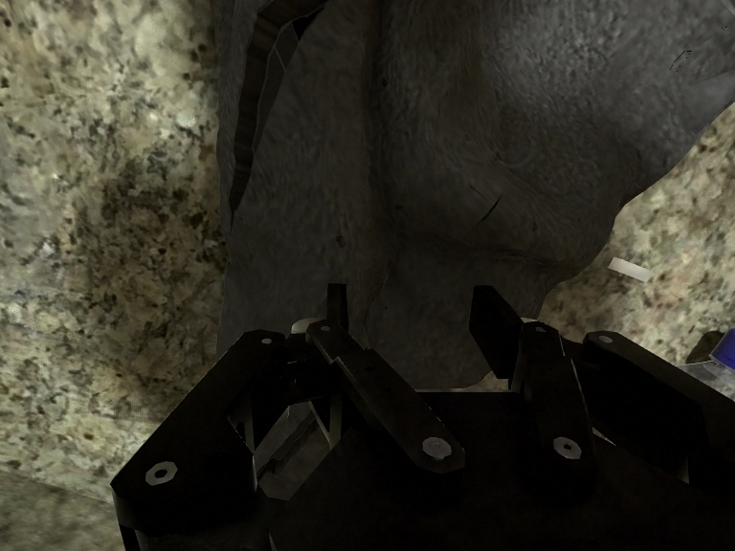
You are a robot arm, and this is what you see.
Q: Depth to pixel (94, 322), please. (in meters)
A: Around 0.245 meters
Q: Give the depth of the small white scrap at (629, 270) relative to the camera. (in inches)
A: Around 10.3 inches
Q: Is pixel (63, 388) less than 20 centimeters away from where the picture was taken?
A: No
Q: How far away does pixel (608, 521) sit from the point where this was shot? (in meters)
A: Around 0.068 meters
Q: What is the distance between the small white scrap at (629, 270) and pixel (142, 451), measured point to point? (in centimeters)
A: Around 28.6 centimeters
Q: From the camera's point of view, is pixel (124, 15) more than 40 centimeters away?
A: No
